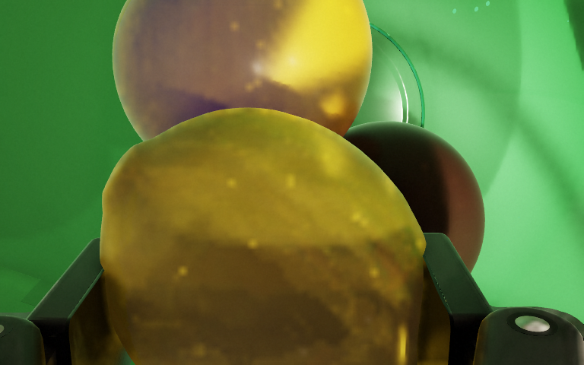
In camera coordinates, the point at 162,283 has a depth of 9.7 centimeters.
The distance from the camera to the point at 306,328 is 9.6 centimeters.
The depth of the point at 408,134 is 16.9 centimeters.
